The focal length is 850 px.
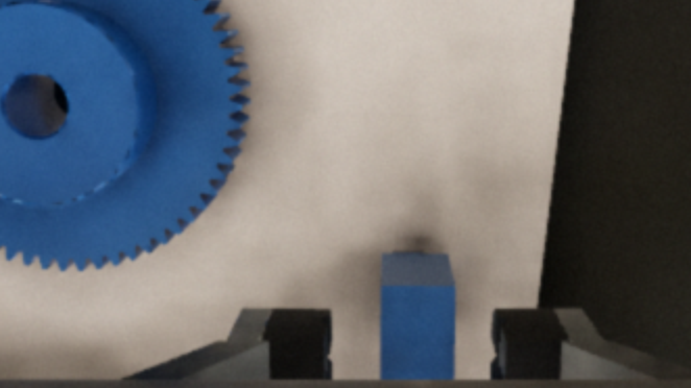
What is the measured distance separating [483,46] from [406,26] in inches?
0.57

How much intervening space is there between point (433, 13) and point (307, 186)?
1.56 inches

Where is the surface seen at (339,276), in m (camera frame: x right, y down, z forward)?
(-0.001, 0.016, 0.163)

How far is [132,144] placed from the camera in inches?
5.47

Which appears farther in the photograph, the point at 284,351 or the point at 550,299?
the point at 550,299

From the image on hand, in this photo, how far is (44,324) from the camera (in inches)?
6.64

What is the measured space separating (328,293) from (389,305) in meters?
0.030

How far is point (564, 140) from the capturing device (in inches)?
6.41

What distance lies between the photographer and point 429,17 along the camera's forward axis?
15.2cm

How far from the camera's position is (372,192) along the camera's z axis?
0.523ft

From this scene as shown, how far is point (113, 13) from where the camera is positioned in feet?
0.474

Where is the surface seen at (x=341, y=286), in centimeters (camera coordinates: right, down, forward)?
(-0.1, 1.8, 16.4)

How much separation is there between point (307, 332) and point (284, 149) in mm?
41

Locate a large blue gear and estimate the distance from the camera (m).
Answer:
[136,119], 0.138 m

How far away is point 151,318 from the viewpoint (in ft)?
0.549

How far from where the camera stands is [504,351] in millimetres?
128
